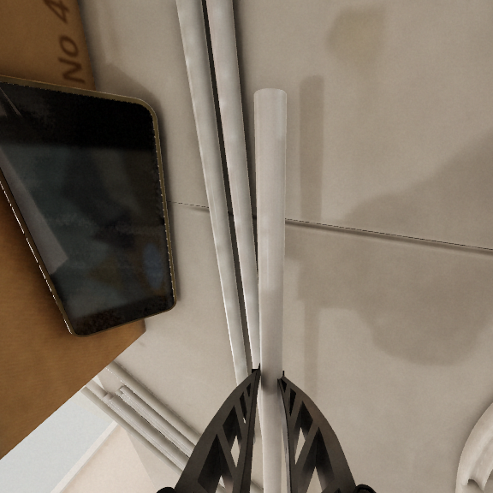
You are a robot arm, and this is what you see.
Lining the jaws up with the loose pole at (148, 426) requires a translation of 22.2 cm left and 31.9 cm down.
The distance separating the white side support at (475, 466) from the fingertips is 19.3 cm.
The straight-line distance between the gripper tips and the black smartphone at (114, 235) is 13.7 cm.
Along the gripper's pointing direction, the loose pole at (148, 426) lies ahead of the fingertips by 18.1 cm.
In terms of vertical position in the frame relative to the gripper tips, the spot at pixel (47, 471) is further down.
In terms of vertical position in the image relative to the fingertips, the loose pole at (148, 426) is further down.
